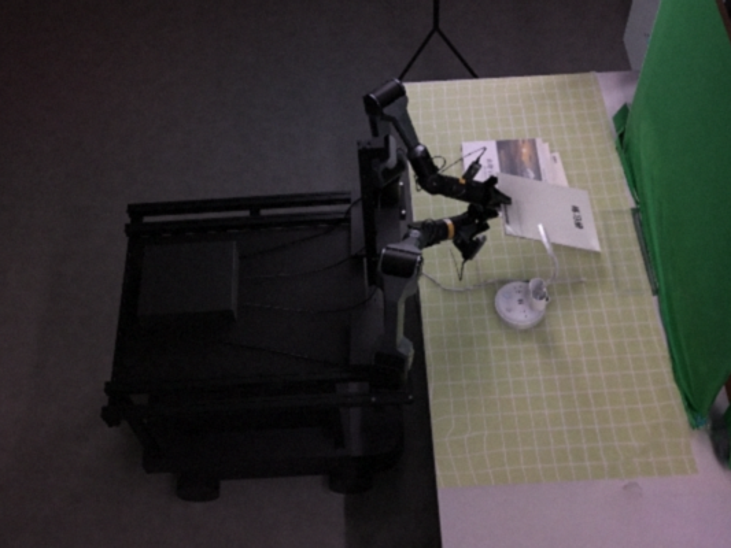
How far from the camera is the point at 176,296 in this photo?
249.6 cm

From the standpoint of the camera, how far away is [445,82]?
2.941 m

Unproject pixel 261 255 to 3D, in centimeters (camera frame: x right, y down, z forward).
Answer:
(-30.1, -5.3, 264.4)

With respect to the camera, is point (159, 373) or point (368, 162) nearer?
point (368, 162)

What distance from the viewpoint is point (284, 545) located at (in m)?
2.897

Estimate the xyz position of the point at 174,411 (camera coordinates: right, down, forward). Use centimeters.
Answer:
(-49.1, 35.5, 235.6)

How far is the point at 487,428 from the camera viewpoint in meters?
2.283

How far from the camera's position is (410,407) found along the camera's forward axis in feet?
10.303

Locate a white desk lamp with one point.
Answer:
(517,310)

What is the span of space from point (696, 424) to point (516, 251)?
66.2 centimetres

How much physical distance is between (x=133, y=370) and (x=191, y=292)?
260 mm

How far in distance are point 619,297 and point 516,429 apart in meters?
0.485

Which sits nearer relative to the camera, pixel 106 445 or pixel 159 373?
pixel 159 373

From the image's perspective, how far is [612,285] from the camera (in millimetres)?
2494

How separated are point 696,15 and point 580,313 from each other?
2.614 ft

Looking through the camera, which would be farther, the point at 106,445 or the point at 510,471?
the point at 106,445

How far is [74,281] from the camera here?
3490mm

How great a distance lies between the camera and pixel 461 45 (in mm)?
4098
